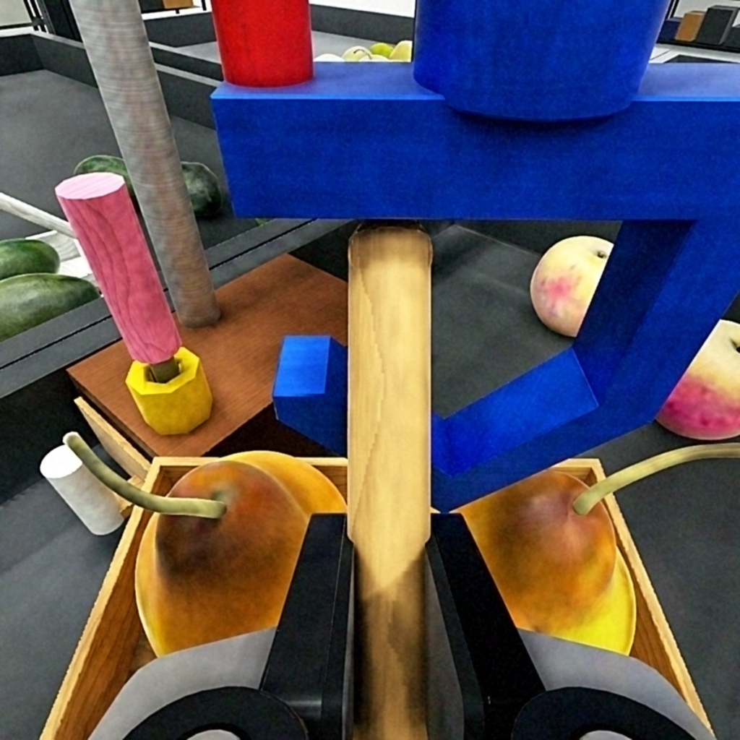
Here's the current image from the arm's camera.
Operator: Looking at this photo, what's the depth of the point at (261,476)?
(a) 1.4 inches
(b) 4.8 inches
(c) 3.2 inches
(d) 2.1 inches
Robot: (b) 4.8 inches
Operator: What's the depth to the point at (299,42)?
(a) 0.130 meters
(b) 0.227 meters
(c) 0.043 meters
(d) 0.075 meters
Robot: (c) 0.043 meters
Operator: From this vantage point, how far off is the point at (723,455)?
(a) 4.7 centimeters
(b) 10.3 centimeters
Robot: (b) 10.3 centimeters
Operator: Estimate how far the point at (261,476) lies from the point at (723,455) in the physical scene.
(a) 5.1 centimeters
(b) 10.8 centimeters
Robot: (b) 10.8 centimeters
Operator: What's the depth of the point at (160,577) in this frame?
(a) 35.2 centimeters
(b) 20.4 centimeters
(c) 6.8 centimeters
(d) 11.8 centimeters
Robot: (d) 11.8 centimeters
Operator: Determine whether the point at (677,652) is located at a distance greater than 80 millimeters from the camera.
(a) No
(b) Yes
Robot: (b) Yes
